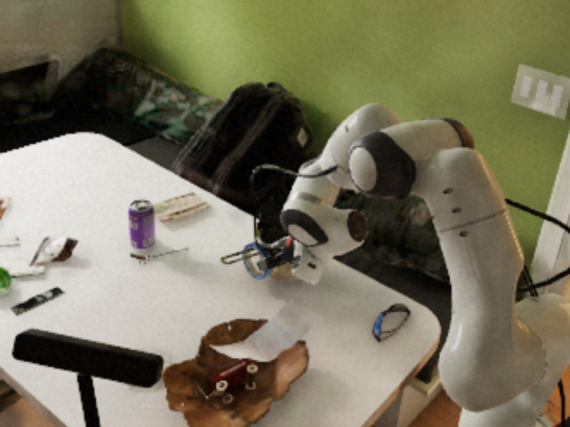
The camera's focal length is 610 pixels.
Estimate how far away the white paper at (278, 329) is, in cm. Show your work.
Real span ≈ 17.5 cm
Endpoints: (231, 357), (305, 315)
Span in the image = √((305 - 231)² + (357 - 315)²) = 85 px
Distance = focal length · real span / span in the image = 610 · 17.5 / 85 = 125.6 cm
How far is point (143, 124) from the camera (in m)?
2.699
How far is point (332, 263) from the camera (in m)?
1.671
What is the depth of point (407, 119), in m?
2.118
